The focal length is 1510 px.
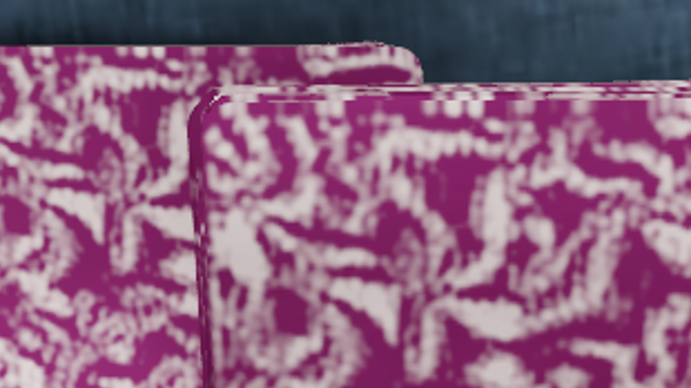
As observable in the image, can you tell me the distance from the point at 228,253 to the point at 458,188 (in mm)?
23

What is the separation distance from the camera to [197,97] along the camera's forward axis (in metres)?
0.182

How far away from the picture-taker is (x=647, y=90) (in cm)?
14.2

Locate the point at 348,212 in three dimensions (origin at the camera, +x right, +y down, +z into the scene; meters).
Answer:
(0.000, 0.002, 0.145)

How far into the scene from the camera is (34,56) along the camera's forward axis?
18.2 cm

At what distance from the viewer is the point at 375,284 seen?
0.147 m

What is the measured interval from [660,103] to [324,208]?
0.110ft

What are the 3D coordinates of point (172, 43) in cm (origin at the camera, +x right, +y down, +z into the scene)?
(-2.1, -1.8, 18.5)

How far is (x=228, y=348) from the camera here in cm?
14.9

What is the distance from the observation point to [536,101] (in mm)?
141

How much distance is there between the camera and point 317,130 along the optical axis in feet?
0.470

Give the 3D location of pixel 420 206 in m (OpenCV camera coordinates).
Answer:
(0.007, 0.001, 0.144)

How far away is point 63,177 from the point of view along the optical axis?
7.28 inches

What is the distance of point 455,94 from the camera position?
0.468 feet
